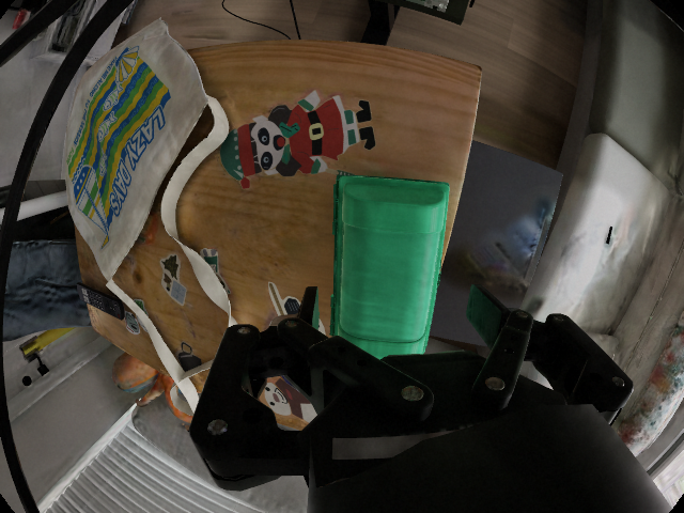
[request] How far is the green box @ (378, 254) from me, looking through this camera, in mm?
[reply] About 173 mm
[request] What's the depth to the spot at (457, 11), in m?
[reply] About 0.340 m
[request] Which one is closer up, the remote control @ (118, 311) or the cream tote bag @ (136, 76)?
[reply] The cream tote bag
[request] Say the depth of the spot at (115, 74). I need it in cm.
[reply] About 25.7 cm
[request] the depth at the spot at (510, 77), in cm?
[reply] About 92.0 cm
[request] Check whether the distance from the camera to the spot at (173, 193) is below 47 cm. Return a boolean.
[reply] True
